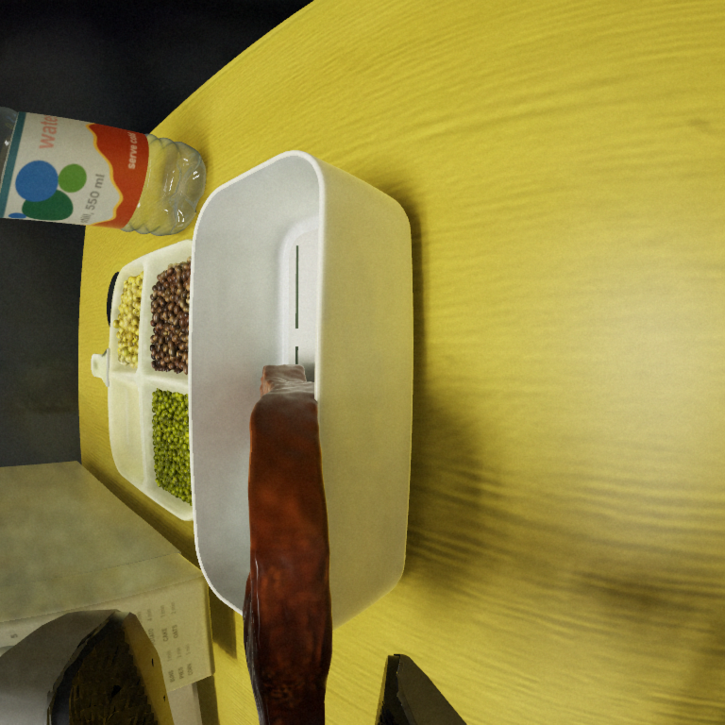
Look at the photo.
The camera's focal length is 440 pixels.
Is the white divided plate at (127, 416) on the left or right of the gripper as seen in the photo? left
hand lined up w/ the spot at (299, 344) to within 3.9 centimetres? no
tool tip to the spot at (311, 184), distance please
In centimeters, please. 14 centimetres
